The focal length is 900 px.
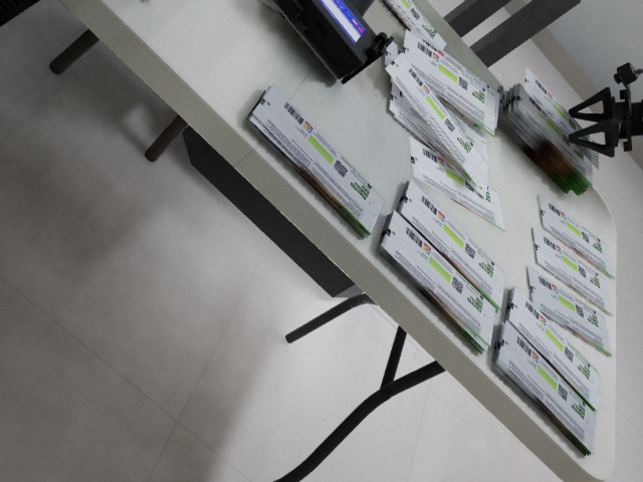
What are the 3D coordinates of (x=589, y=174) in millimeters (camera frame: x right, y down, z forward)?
(479, -119, 1611)

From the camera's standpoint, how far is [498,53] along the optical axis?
6.659 ft

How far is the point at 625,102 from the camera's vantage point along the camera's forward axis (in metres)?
1.526

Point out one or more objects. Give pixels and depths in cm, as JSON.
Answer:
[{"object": "white flat packet", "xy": [587, 375], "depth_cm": 135.6}]

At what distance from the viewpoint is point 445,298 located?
3.852 ft

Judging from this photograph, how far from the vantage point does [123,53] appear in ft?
3.386

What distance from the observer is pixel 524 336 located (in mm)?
1283

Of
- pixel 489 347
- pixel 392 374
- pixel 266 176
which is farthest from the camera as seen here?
pixel 392 374

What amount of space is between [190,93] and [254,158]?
10.6cm

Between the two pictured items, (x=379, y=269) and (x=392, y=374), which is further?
(x=392, y=374)

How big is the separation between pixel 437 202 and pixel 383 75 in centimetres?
21.7

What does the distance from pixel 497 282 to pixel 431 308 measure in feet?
0.550

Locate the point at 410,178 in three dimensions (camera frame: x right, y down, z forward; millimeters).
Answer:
(127, -89, 1286)

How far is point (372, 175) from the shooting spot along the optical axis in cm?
121.9

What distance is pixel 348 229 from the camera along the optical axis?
1123mm

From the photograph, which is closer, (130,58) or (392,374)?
(130,58)

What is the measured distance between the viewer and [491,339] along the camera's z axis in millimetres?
1240

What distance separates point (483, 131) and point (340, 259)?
0.512 meters
